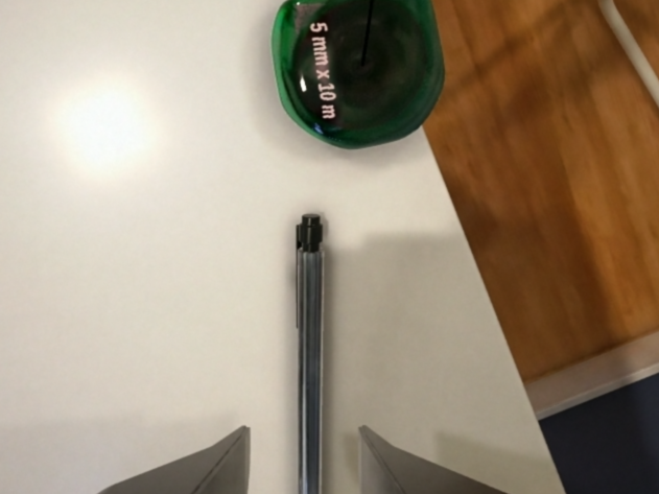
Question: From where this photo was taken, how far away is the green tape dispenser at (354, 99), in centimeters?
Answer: 20.2 cm from the camera.

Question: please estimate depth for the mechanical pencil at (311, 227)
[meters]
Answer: Approximately 0.222 m.

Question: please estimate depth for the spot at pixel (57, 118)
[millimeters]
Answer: I'd say 217 mm.

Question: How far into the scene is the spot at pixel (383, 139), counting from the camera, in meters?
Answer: About 0.208 m from the camera.

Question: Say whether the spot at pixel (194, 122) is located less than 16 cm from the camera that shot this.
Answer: nope

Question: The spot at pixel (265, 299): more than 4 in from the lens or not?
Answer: yep

